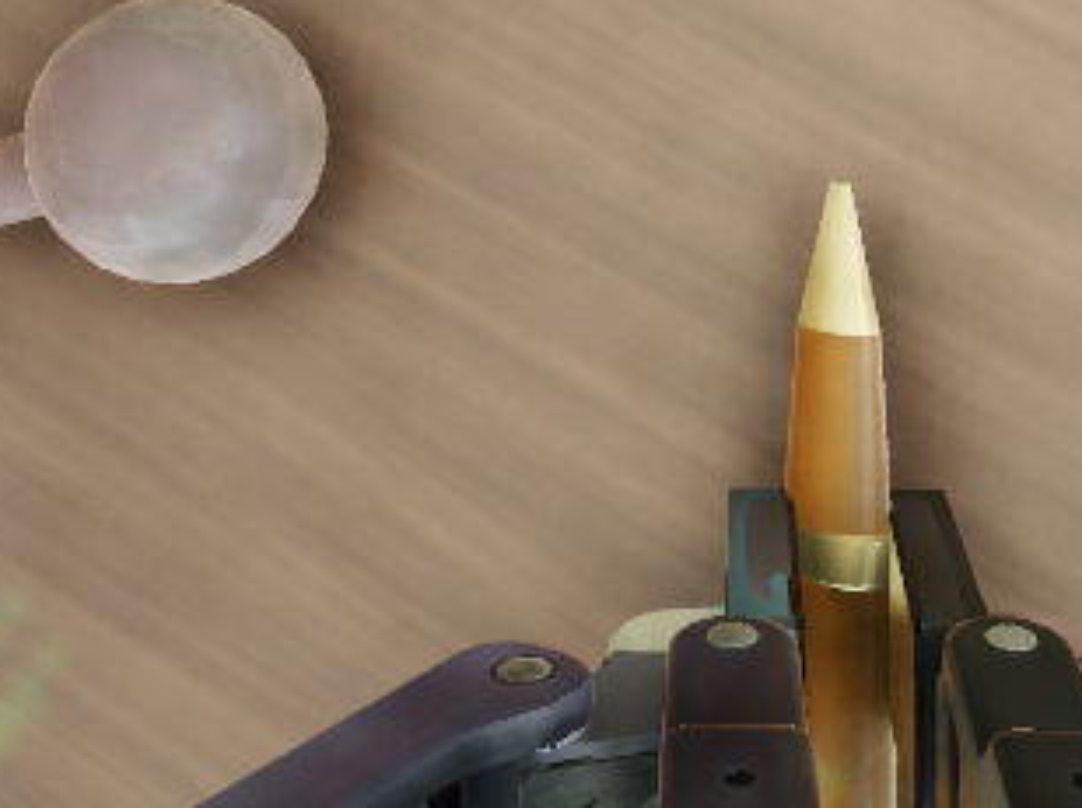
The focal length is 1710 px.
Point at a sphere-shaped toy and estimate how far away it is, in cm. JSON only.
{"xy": [117, 113], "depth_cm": 19.4}
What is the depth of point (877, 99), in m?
0.212
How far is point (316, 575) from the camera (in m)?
0.226
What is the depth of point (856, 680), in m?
0.186
